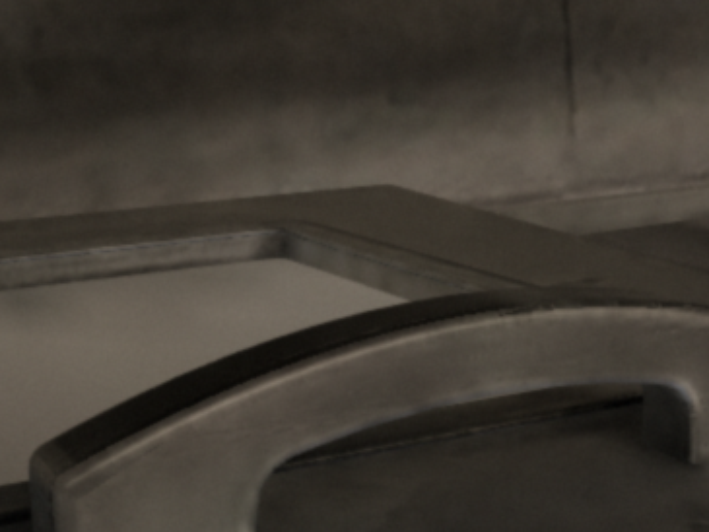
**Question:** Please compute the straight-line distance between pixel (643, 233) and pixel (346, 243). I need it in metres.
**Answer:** I'd say 0.086 metres.

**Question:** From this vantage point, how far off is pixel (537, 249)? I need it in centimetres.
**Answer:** Somewhere near 36.8 centimetres.

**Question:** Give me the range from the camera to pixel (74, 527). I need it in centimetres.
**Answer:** That's 16.3 centimetres.

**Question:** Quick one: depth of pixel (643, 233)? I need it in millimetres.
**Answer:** Maybe 389 millimetres.

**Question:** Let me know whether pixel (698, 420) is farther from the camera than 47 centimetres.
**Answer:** No.

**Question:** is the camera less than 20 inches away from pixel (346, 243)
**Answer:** Yes.

